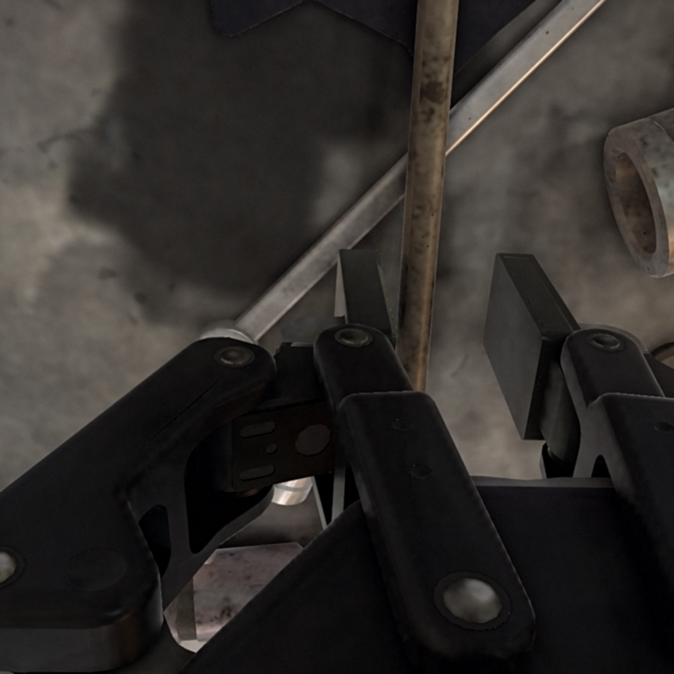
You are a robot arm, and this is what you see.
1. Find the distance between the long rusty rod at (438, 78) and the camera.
15.0 centimetres
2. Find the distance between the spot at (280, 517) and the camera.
21.5 centimetres
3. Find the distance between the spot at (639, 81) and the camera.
16.6 centimetres
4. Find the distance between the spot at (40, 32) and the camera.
15.5 centimetres
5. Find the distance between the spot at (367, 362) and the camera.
11.9 centimetres
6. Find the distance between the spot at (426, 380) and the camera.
17.6 centimetres
